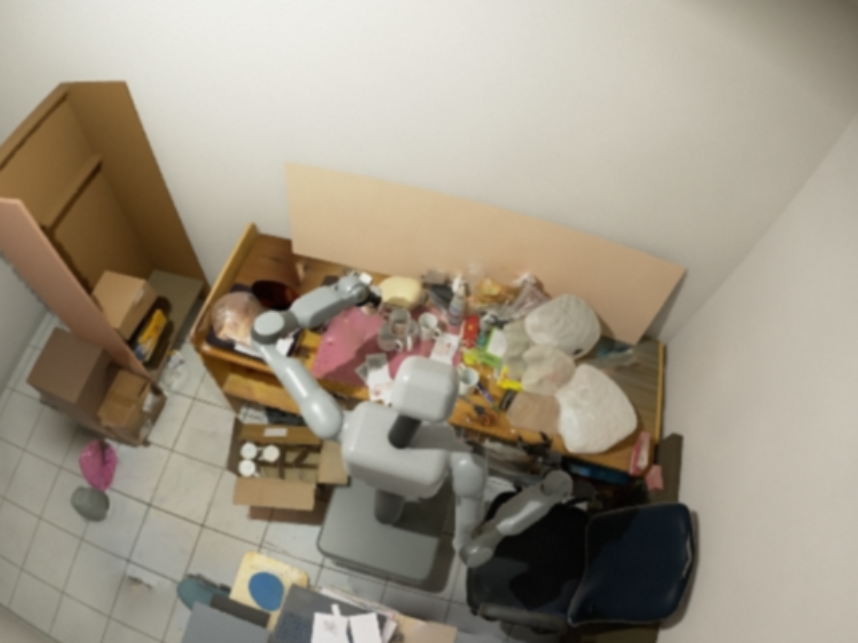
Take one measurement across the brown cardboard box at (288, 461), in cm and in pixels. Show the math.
Physical size ≈ 41.5 cm
Edges: (281, 508), (294, 426)
Size in the image = sqrt((294 - 281)^2 + (508 - 426)^2) = 83 px
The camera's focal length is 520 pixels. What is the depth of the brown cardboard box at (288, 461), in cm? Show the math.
Distance from the camera = focal length * physical size / size in the image = 520 * 41.5 / 83 = 260.0 cm
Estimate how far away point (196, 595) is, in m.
2.16
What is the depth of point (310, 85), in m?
1.62
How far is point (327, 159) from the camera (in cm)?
193.4
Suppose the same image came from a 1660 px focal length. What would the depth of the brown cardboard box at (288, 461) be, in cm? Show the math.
Distance from the camera = focal length * physical size / size in the image = 1660 * 41.5 / 83 = 830.0 cm
